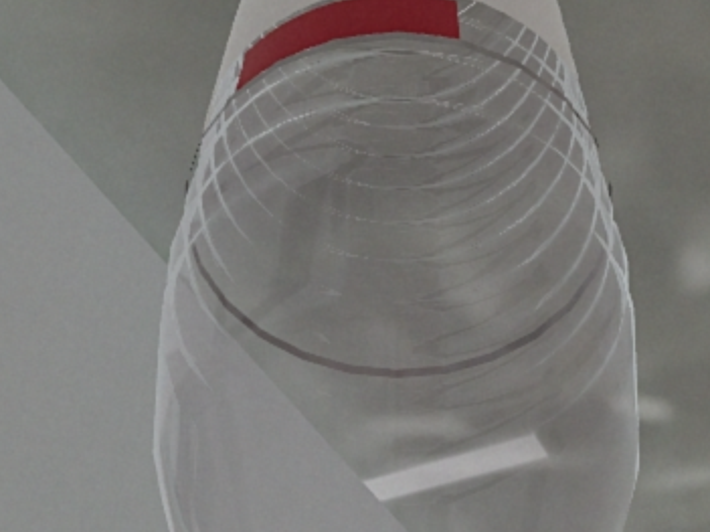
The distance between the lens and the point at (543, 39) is 147 millimetres.
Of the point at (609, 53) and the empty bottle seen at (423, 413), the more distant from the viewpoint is the point at (609, 53).
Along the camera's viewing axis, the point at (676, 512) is 415 millimetres out.
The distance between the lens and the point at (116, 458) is 271 millimetres.
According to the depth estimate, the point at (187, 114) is 286 millimetres from the camera.
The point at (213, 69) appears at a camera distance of 275 millimetres.
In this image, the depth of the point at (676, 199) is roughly 299 millimetres.
